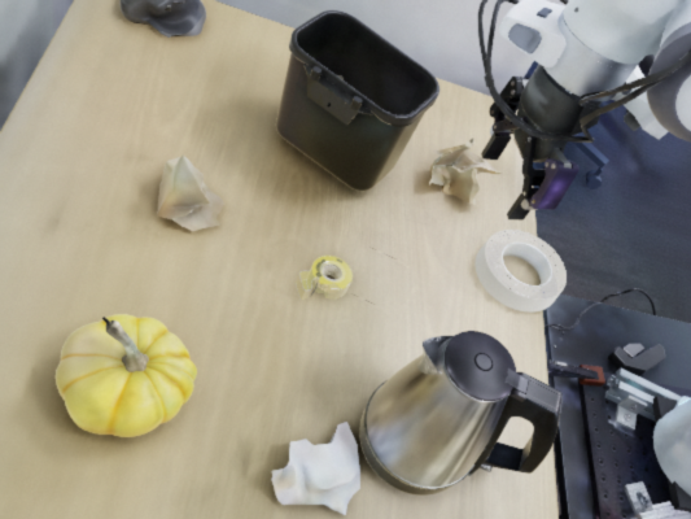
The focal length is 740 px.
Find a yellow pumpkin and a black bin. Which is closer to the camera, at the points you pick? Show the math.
Yellow pumpkin: at (134, 365), depth ≈ 72.3 cm
Black bin: at (359, 122), depth ≈ 95.2 cm
Compare the depths: 72.3 < 95.2
Answer: yellow pumpkin
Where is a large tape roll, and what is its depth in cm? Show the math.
Position in the image: (533, 301)
Opposite edges: (488, 238), (553, 303)
Apparent size = √((553 − 488)² + (303 − 238)²) = 92 px
Real size ≈ 13.1 cm
Depth = focal length × real size ÷ apparent size = 740 × 13.1 ÷ 92 = 105.4 cm
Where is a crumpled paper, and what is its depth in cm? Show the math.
Position in the image: (199, 199)
Opposite edges: (159, 189), (220, 197)
Apparent size = √((220 − 159)² + (197 − 189)²) = 62 px
Real size ≈ 7.6 cm
Depth = focal length × real size ÷ apparent size = 740 × 7.6 ÷ 62 = 90.7 cm
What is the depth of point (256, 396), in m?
0.827
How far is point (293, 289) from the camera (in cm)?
92.5
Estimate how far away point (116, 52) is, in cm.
103.6
